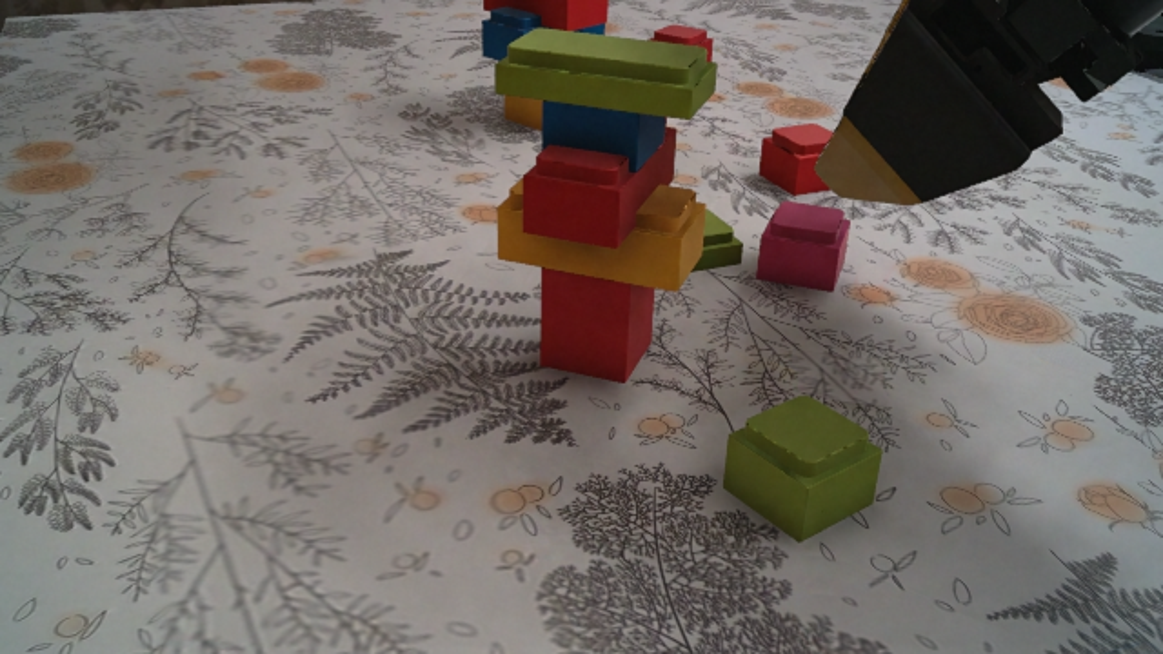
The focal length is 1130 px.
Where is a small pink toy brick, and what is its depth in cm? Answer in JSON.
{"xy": [807, 244], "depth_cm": 44.7}
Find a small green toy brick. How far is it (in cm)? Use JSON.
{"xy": [795, 453], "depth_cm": 31.1}
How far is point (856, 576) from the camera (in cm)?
30.3
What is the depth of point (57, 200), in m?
0.514
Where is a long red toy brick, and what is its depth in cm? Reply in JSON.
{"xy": [586, 193], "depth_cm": 34.1}
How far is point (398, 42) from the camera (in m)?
0.770
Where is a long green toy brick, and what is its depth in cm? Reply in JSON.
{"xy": [667, 73], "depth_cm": 33.5}
